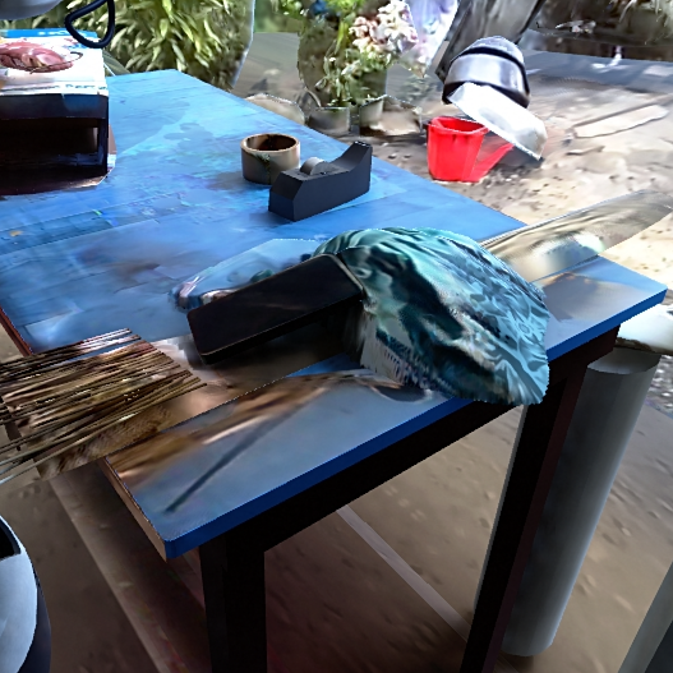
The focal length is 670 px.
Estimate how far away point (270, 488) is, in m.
0.469
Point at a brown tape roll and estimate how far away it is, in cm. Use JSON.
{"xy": [270, 157], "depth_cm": 92.2}
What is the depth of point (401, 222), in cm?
85.6
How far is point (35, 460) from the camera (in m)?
0.468
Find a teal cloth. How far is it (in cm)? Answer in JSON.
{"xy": [399, 331], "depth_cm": 57.3}
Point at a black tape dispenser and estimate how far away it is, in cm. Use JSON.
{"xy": [325, 192], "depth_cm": 86.3}
